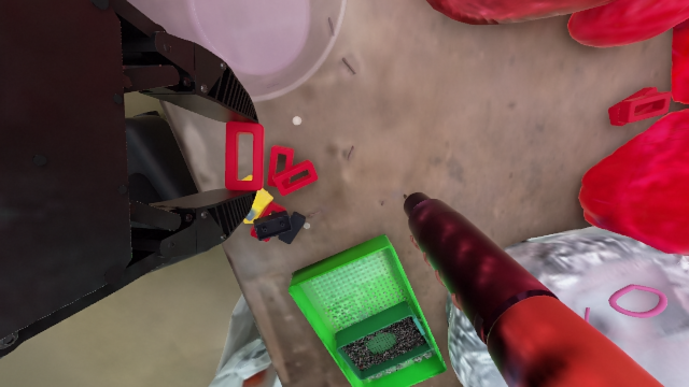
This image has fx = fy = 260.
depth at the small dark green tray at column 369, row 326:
0.360 m
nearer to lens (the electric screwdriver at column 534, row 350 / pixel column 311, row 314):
The electric screwdriver at column 534, row 350
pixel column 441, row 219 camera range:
0.154 m
